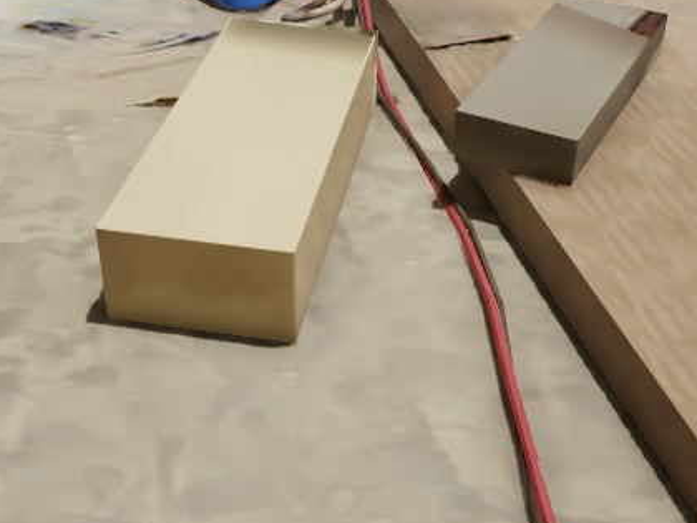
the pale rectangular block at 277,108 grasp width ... 2.7 inches
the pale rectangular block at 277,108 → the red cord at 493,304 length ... 4.0 inches
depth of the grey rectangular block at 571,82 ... 14.8 inches
